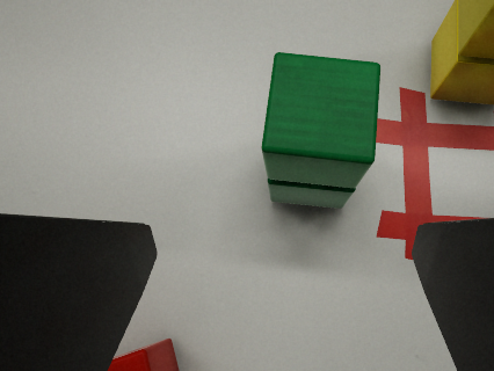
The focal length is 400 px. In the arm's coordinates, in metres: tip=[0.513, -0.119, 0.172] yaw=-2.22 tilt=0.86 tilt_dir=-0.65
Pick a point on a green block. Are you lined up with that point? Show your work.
Green block: at (303, 137)
Spot straight below the gripper: (287, 265)
Gap right in the picture ~ 0.007 m
Gap up in the picture ~ 0.050 m
Picture right, in the arm's axes = (cos(yaw), sin(yaw)) = (cos(-2.22), sin(-2.22)) = (-0.605, -0.797)
Picture up, in the arm's axes = (-sin(yaw), cos(yaw)) = (0.797, -0.605)
Move = gap right * picture right + gap up * picture up = 0.007 * (-0.605, -0.797) + 0.050 * (0.797, -0.605) = (0.036, -0.036) m
Target = tip + move = (0.513, -0.119) + (0.036, -0.036) = (0.549, -0.155) m
Length of the move = sqrt(0.036**2 + (-0.036)**2) = 0.051 m
Lined up (within 0.02 m)? 0.051 >= 0.02, so no
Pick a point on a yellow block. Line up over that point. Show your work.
Yellow block: at (453, 71)
Spot straight below the gripper: (287, 265)
Gap right in the picture ~ 0.104 m
Gap up in the picture ~ 0.118 m
Picture right, in the arm's axes = (cos(yaw), sin(yaw)) = (cos(-2.22), sin(-2.22)) = (-0.605, -0.797)
Picture up, in the arm's axes = (-sin(yaw), cos(yaw)) = (0.797, -0.605)
Move = gap right * picture right + gap up * picture up = 0.104 * (-0.605, -0.797) + 0.118 * (0.797, -0.605) = (0.031, -0.154) m
Target = tip + move = (0.513, -0.119) + (0.031, -0.154) = (0.544, -0.273) m
Length of the move = sqrt(0.031**2 + (-0.154)**2) = 0.157 m
Lined up before moving (within 0.02 m)? 0.157 >= 0.02, so no
